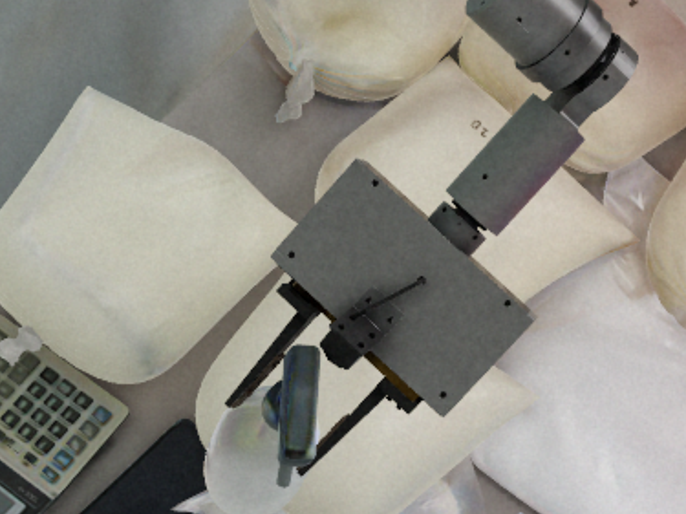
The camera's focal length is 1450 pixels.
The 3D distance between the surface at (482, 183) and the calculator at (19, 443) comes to 525 mm.
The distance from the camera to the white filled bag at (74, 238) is 1165 mm.
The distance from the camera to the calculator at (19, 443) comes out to 1217 mm.
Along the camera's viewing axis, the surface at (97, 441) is 1225 mm out.
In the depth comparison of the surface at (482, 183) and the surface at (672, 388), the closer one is the surface at (482, 183).
